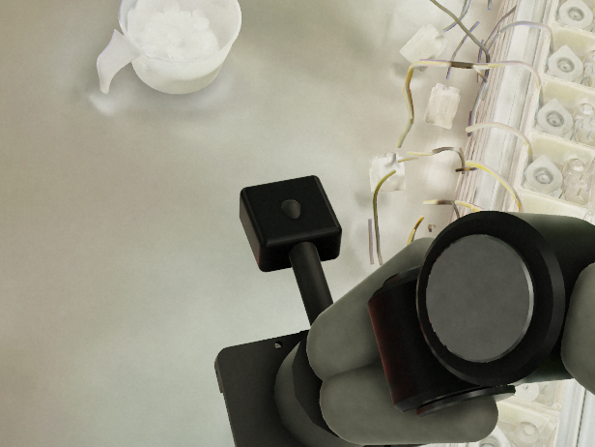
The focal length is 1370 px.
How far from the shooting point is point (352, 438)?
1.954ft

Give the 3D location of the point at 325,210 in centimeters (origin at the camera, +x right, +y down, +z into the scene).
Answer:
(1.4, -0.6, 67.1)

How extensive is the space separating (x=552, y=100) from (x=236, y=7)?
282mm

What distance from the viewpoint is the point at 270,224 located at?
2.172ft

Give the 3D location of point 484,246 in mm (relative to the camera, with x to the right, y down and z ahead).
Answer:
(67, 8, 496)

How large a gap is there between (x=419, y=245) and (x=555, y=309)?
0.103m

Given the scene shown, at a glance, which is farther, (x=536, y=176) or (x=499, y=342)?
(x=536, y=176)

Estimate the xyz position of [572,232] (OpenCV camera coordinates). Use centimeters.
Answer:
(10.1, 0.3, 50.8)

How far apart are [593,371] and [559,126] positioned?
0.500 m

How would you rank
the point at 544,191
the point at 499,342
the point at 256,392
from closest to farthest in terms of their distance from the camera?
1. the point at 499,342
2. the point at 256,392
3. the point at 544,191

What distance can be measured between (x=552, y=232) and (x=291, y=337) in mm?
197

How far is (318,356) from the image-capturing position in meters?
0.599

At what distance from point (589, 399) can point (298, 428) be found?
287 mm

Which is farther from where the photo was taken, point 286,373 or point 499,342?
point 286,373

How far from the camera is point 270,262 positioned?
0.664m

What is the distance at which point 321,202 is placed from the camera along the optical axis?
67.4cm

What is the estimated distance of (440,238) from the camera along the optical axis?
0.513 meters

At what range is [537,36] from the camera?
3.348ft

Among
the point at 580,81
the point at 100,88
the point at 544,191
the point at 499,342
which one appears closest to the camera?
the point at 499,342

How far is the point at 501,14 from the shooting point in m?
1.162

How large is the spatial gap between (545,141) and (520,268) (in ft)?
1.523

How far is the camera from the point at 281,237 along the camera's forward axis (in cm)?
65.7
